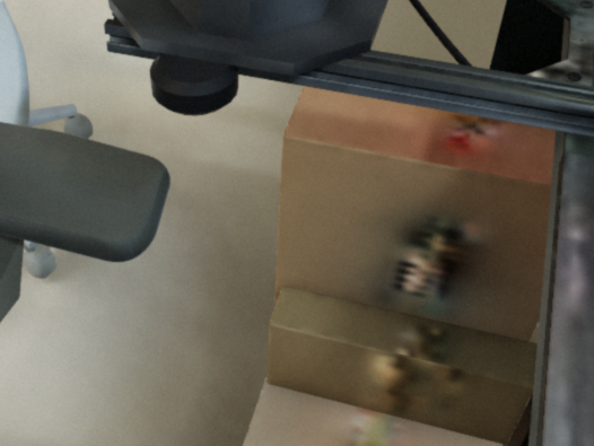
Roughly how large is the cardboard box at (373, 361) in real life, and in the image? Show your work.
Real size ~ 23.9 cm
Opposite edges: (268, 337), (529, 397)
Size in the image = sqrt((529 - 268)**2 + (397 - 337)**2) = 268 px
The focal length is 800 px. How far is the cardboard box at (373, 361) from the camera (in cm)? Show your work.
Depth = focal length * real size / size in the image = 800 * 23.9 / 268 = 71.3 cm
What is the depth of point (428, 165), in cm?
62.1
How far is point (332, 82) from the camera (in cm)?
47.6
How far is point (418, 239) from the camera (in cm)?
68.1
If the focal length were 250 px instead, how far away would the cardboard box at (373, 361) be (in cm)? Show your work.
Depth = focal length * real size / size in the image = 250 * 23.9 / 268 = 22.3 cm
